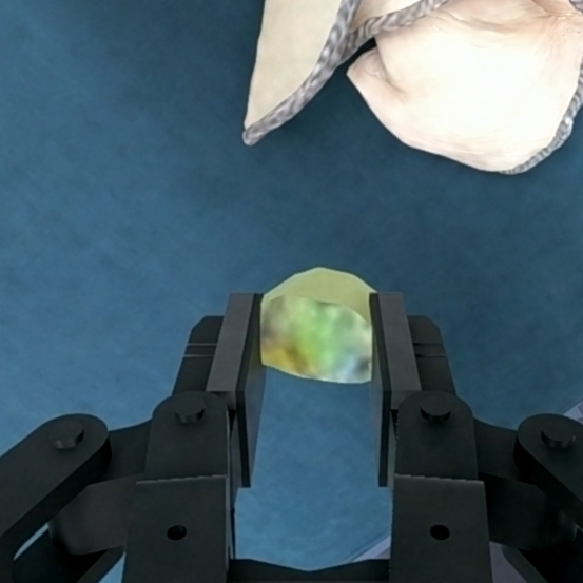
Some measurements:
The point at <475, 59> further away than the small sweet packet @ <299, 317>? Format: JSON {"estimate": true}
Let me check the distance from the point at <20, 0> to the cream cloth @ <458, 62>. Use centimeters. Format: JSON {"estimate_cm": 17}
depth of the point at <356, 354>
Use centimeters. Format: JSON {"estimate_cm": 16}
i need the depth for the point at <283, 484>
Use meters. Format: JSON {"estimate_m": 0.43}
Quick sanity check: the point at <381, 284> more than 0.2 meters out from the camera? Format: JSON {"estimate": true}
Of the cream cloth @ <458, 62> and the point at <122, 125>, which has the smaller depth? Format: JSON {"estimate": "cream cloth @ <458, 62>"}
